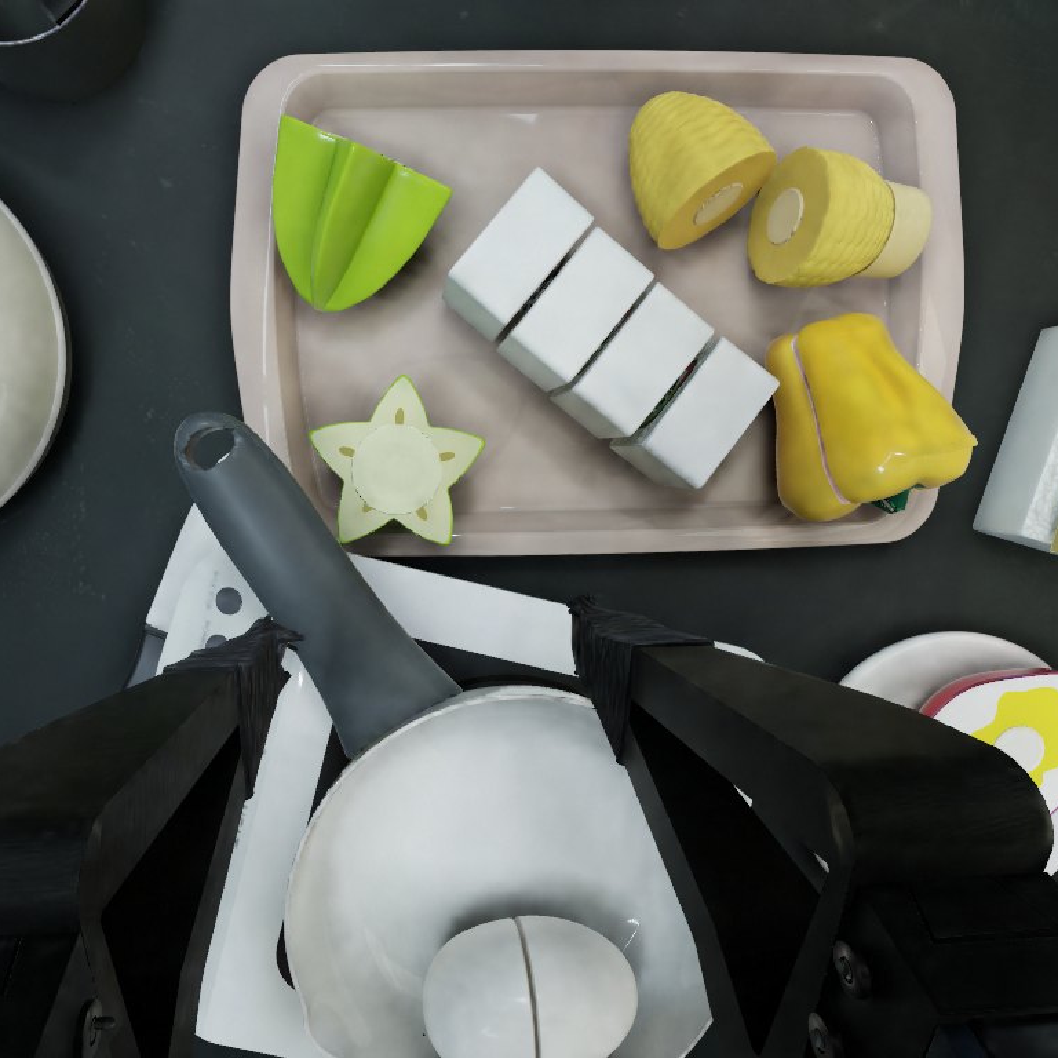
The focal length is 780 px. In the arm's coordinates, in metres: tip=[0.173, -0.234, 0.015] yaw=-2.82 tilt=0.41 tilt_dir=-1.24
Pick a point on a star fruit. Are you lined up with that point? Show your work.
Star fruit: pixel (401, 474)
Where the gripper would land: (423, 572)
Error right in the image ≈ -0.005 m
Error up in the image ≈ 0.028 m
Image right, in the arm's axes = (cos(yaw), sin(yaw)) = (cos(-2.82), sin(-2.82)) = (-0.949, -0.316)
Image up, in the arm's axes = (-sin(yaw), cos(yaw)) = (0.316, -0.949)
Move = error right · image right + error up · image up = -0.005 · (-0.949, -0.316) + 0.028 · (0.316, -0.949) = (0.014, -0.025) m
New position = tip + move = (0.173, -0.234) + (0.014, -0.025) = (0.187, -0.259) m
Distance to move = √(0.014² + (-0.025)²) = 0.029 m
Lined up (within 0.02 m)? 0.029 ≥ 0.02, so no
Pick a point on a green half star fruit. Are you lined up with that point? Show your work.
Green half star fruit: pixel (338, 196)
Where the gripper would land: (423, 572)
Error right in the image ≈ -0.019 m
Error up in the image ≈ 0.100 m
Image right, in the arm's axes = (cos(yaw), sin(yaw)) = (cos(-2.82), sin(-2.82)) = (-0.949, -0.316)
Image up, in the arm's axes = (-sin(yaw), cos(yaw)) = (0.316, -0.949)
Move = error right · image right + error up · image up = -0.019 · (-0.949, -0.316) + 0.100 · (0.316, -0.949) = (0.050, -0.089) m
New position = tip + move = (0.173, -0.234) + (0.050, -0.089) = (0.223, -0.323) m
Distance to move = √(0.050² + (-0.089)²) = 0.102 m
Lined up (within 0.02 m)? 0.102 ≥ 0.02, so no
